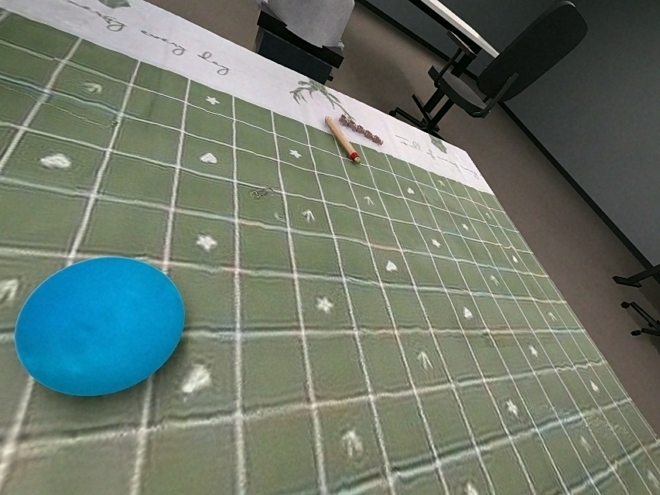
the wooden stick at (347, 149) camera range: 0.42 meters
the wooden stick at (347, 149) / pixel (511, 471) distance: 0.39 meters
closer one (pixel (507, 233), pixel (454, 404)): pixel (454, 404)
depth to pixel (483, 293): 0.39 meters
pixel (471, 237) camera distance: 0.46 meters
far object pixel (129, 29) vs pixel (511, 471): pixel (129, 29)
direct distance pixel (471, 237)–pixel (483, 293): 0.11 meters
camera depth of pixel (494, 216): 0.56 meters
